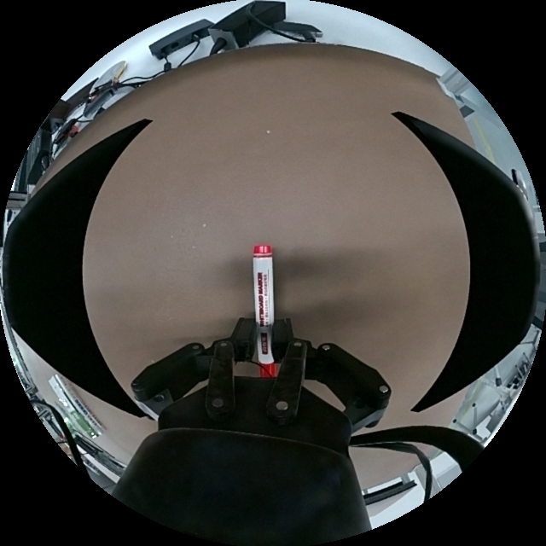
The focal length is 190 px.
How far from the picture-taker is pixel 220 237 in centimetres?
19.2

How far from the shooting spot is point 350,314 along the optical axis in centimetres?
19.8

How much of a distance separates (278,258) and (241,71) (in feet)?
0.921

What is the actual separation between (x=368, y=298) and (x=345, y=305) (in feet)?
0.099

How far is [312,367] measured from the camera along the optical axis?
10.9cm

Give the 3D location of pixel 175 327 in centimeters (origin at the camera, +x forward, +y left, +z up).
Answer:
(21.0, 12.3, -6.8)

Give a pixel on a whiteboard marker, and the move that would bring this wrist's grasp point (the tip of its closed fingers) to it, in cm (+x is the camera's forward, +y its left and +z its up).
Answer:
(264, 272), offset (-1.7, 0.0, 5.3)

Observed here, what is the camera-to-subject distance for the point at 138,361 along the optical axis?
0.732 feet

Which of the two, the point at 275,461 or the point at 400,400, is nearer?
the point at 275,461

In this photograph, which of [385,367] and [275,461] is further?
[385,367]

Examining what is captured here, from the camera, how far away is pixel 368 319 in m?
0.198

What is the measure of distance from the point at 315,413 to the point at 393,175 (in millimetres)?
243

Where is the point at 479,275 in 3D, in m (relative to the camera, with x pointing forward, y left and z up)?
(0.009, -0.016, 0.000)

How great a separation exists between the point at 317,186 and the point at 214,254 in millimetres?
131

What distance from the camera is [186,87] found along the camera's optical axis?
0.532 feet

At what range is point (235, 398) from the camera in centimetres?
7.2

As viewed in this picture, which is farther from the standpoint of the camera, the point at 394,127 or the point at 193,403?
the point at 394,127

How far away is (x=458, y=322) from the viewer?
0.637ft
